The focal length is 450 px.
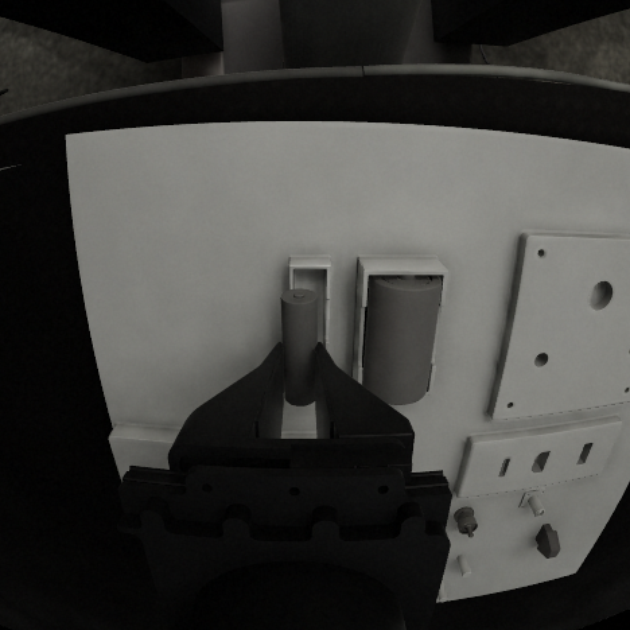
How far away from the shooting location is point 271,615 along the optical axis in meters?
0.079

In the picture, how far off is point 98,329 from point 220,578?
0.167 meters

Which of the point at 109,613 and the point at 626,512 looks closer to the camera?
the point at 626,512

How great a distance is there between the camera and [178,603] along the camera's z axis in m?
0.100

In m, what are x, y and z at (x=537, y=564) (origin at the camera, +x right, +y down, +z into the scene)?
(0.200, 0.231, 0.327)

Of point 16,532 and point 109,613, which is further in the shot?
point 109,613

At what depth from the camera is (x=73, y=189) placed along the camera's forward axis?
0.626 ft

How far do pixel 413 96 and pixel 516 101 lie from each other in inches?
2.11

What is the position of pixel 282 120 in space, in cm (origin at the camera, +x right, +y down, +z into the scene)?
(-1.5, -8.9, 19.0)

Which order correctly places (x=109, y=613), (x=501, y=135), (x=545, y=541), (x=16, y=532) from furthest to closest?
(x=109, y=613) → (x=16, y=532) → (x=545, y=541) → (x=501, y=135)

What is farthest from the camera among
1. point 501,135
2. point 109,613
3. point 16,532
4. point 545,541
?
point 109,613

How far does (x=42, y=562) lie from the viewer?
0.332 m

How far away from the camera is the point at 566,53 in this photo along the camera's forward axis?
2.709 ft

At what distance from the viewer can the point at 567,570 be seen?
0.339m

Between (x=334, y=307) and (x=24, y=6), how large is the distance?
36.9 cm

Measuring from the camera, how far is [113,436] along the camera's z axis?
0.774 feet

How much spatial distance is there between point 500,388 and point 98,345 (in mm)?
223

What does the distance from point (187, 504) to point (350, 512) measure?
3.8cm

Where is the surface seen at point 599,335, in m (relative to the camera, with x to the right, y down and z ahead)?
(0.164, 0.016, 0.221)

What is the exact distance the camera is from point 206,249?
20.5cm

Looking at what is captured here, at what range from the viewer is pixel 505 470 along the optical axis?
260 millimetres

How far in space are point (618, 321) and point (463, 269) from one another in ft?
0.350
